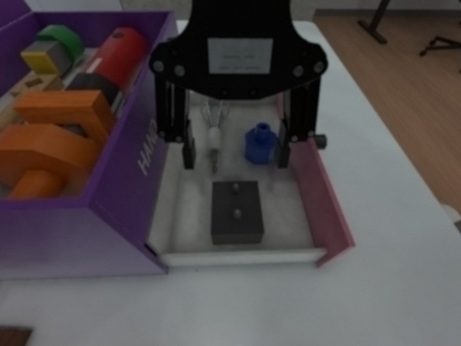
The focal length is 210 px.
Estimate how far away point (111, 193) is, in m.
0.09
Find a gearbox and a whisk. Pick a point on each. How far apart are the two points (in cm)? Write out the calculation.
Gearbox: pixel (258, 153), depth ≈ 20.8 cm
Whisk: pixel (213, 136), depth ≈ 22.9 cm
Gap in the image plane ≈ 5.1 cm
Depth gap = 22.9 − 20.8 = 2.1 cm
Distance = √(gap in the image plane² + depth gap²) = √(5.1² + 2.1²) = 5.5 cm
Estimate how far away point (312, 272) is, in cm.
16.7
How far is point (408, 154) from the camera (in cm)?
122.3
